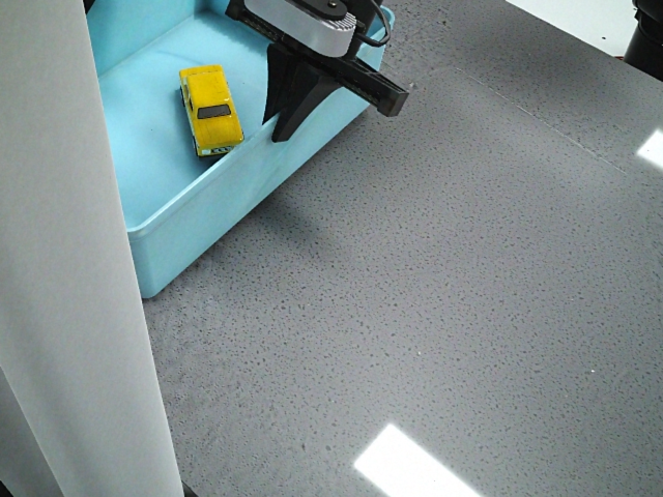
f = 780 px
Distance of the spot at (296,211) relative to the spot at (649,163)? Use mm.
=> 341 millimeters
i need the depth for the yellow toy car at (208,140)
Use mm.
=> 665 millimeters
Depth ordering question: the spot at (649,163) in front of the spot at (84,368) relative to the camera?
=> No
